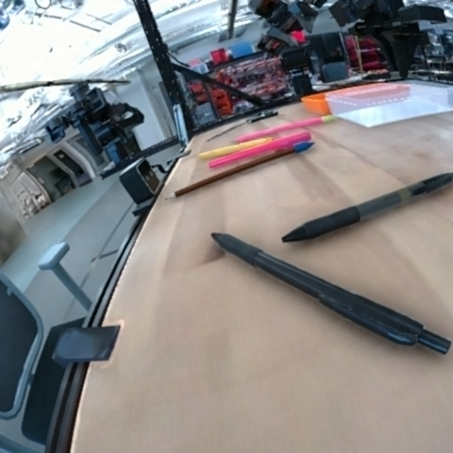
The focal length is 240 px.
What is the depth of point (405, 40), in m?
0.206
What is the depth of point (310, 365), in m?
0.079
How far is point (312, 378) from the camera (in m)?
0.074
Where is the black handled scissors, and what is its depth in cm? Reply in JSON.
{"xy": [257, 119], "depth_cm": 52.3}
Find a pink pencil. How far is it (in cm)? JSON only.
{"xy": [327, 119], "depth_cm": 34.3}
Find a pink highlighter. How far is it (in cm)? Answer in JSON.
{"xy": [277, 142], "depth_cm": 28.9}
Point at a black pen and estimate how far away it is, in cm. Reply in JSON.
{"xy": [411, 191], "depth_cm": 12.9}
